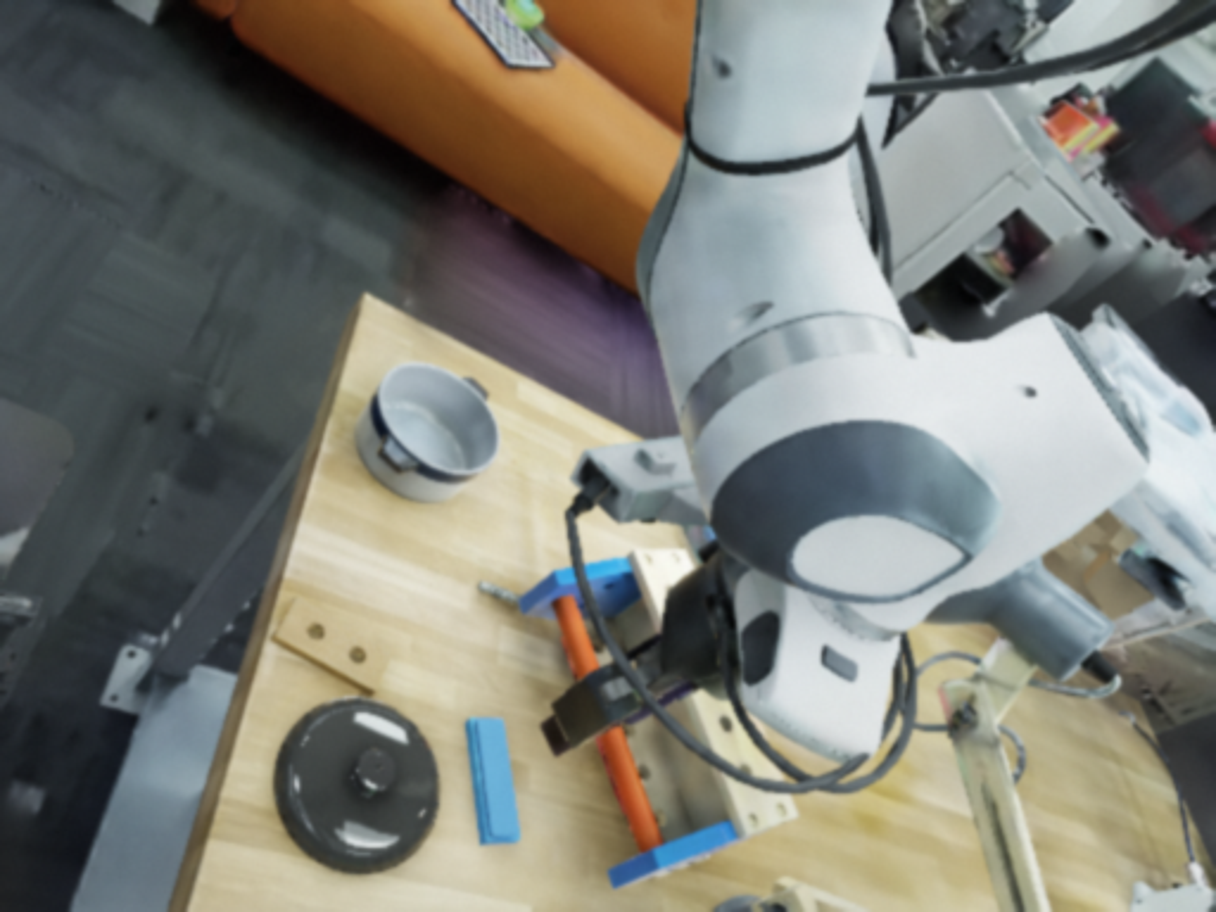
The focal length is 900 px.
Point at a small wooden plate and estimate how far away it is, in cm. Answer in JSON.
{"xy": [333, 663], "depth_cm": 67.3}
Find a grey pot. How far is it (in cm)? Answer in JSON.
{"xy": [423, 421], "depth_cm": 88.8}
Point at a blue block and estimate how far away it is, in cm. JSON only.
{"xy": [488, 754], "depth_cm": 70.7}
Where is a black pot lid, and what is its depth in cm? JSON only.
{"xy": [381, 763], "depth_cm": 62.9}
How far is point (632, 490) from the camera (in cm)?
41.1
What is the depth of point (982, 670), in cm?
63.6
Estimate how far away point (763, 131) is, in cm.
31.6
